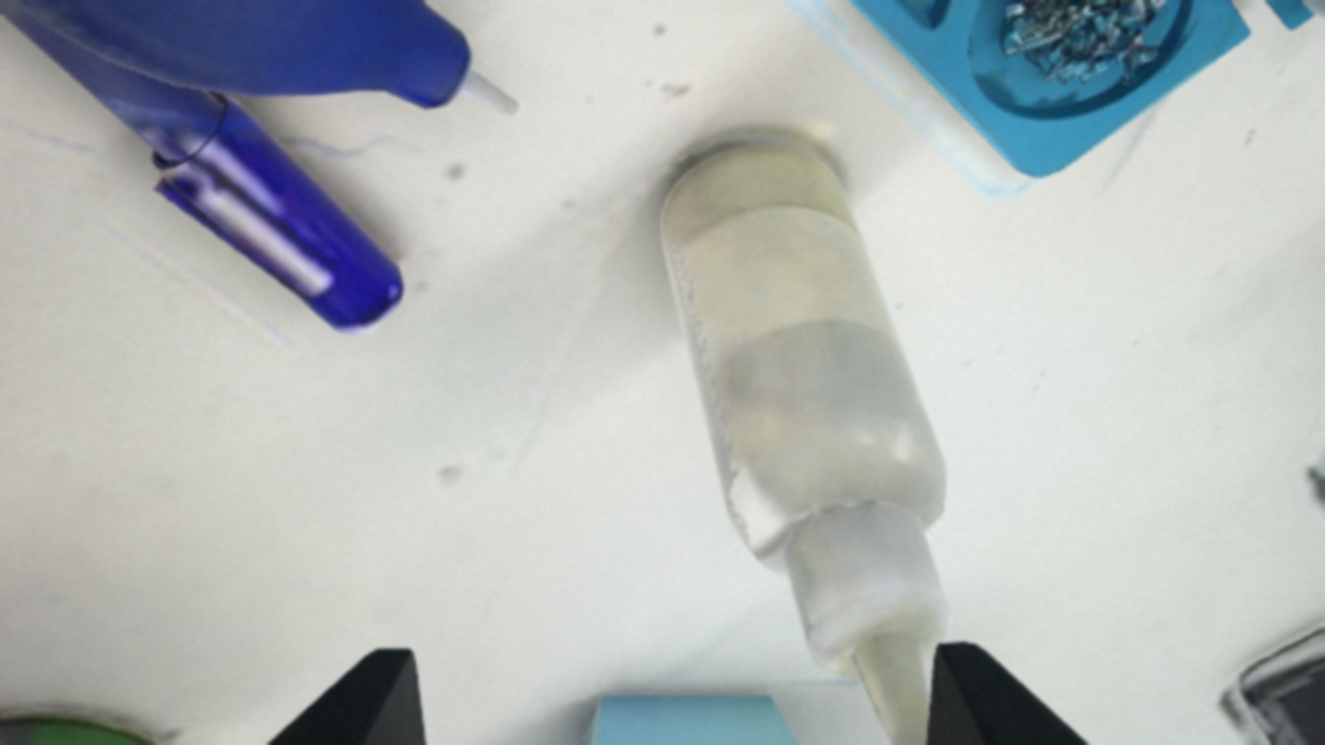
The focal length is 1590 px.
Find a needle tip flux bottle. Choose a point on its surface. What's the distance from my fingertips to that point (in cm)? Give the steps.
Where the fingertips would meet: pixel (675, 713), depth ~ 11.5 cm
Needle tip flux bottle: pixel (816, 323), depth ~ 24.3 cm
Ahead = object depth - fingertip depth = 24.3 - 11.5 = 12.8 cm
Right of the fingertips ~ 2.3 cm
Down from the fingertips ~ -3.2 cm
Total distance = sqrt(ahead**2 + right**2 + down**2) = sqrt(12.8**2 + 2.3**2 + (-3.2)**2) = 13.4 cm
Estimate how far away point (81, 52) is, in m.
0.223
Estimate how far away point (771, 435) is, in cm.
23.1
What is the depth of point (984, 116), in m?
0.272
